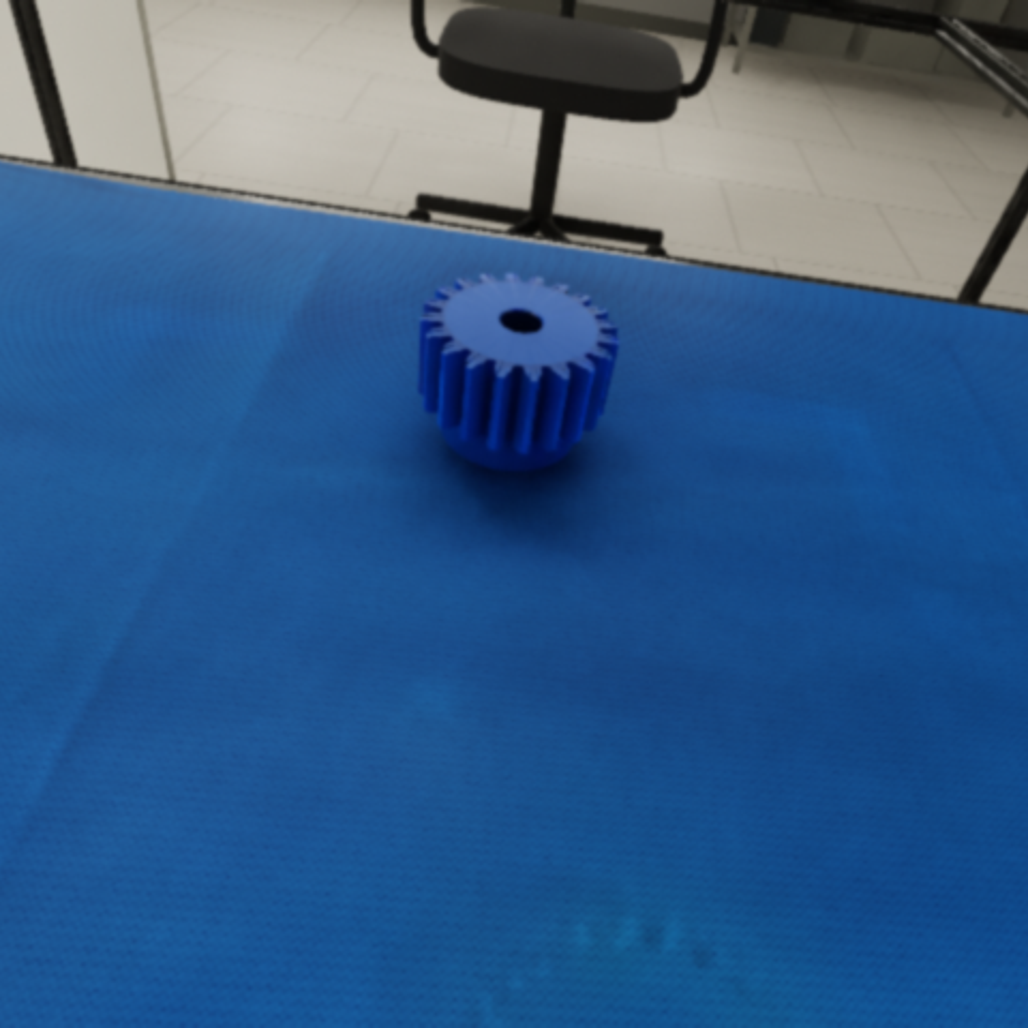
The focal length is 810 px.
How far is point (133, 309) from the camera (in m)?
0.323
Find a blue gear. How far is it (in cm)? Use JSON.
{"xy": [521, 363], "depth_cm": 24.9}
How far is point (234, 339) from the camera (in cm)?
31.7
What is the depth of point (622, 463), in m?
0.294
